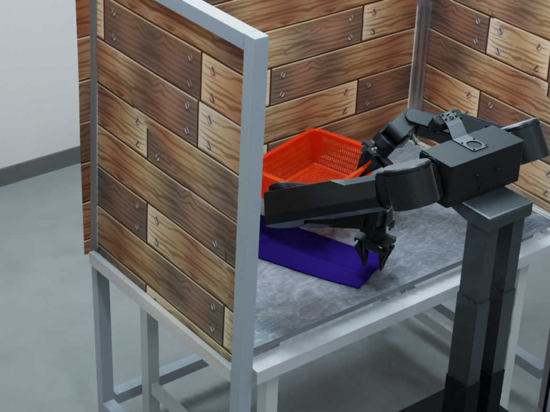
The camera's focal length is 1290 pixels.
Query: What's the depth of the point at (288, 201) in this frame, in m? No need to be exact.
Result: about 3.3 m
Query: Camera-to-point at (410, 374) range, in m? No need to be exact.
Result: about 4.5 m
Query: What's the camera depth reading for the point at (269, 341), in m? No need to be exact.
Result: about 3.3 m
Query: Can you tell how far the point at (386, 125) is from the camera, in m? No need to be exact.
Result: about 3.8 m
